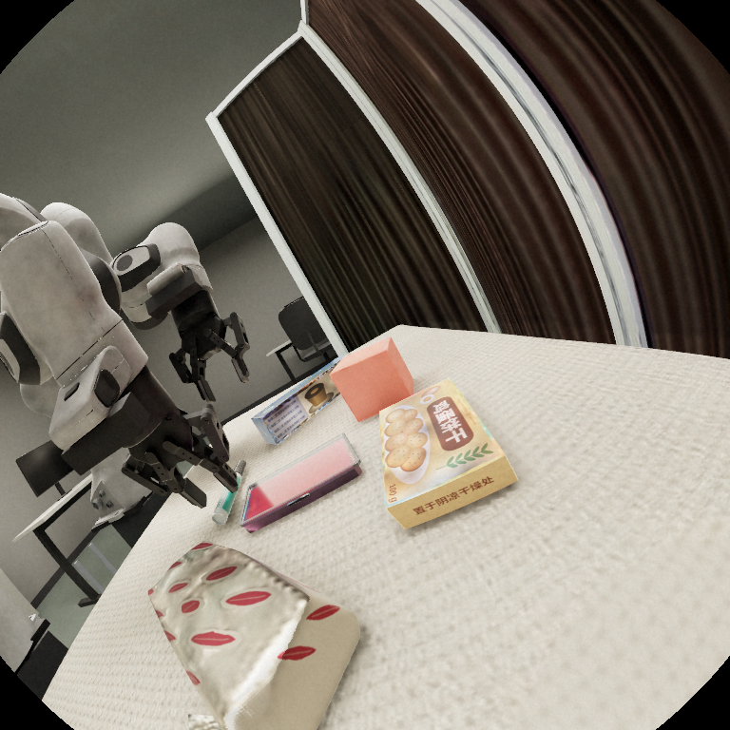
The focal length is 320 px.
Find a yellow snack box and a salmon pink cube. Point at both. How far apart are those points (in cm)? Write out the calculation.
Yellow snack box: at (414, 431), depth ≈ 24.1 cm
Salmon pink cube: at (370, 393), depth ≈ 36.9 cm
Offset in the image plane ≈ 3.6 cm
Depth offset = 36.9 - 24.1 = 12.8 cm
Distance = sqrt(offset in the image plane^2 + depth offset^2) = sqrt(3.6^2 + 12.8^2) = 13.3 cm
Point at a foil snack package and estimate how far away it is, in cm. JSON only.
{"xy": [272, 669], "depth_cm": 7.8}
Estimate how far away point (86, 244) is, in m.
0.440
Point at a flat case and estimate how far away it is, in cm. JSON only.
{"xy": [304, 487], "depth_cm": 26.1}
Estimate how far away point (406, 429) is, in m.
0.251
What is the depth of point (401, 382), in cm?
35.9
